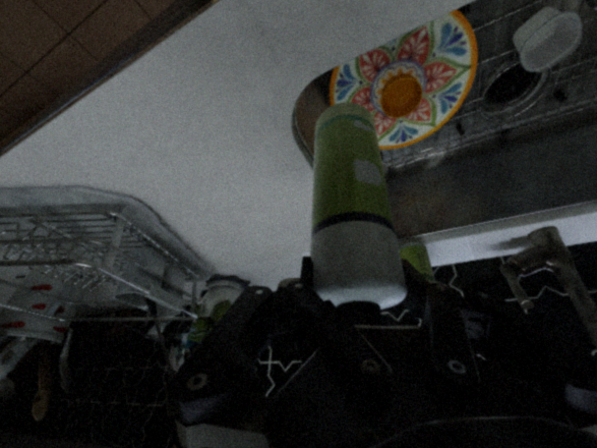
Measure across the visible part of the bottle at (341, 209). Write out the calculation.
Physical size ≈ 5.6 cm
Edge pixels: (312, 215), (389, 200)
Apparent size = √((389 - 312)² + (215 - 200)²) = 78 px
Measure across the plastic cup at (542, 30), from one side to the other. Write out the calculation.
Physical size ≈ 8.2 cm
Edge pixels: (532, 15), (563, 58)
Apparent size = √((563 - 532)² + (58 - 15)²) = 53 px
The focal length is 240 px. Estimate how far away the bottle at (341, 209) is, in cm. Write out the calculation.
Distance = focal length · physical size / apparent size = 240 · 5.6 / 78 = 17.2 cm
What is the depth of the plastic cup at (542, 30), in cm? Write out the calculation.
Distance = focal length · physical size / apparent size = 240 · 8.2 / 53 = 37.1 cm
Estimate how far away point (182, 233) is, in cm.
51.5
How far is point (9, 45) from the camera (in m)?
1.006
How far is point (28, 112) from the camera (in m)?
1.252
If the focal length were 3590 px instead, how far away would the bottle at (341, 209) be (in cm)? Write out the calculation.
Distance = focal length · physical size / apparent size = 3590 · 5.6 / 78 = 257.7 cm
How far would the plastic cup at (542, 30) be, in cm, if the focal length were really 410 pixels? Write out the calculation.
Distance = focal length · physical size / apparent size = 410 · 8.2 / 53 = 63.4 cm
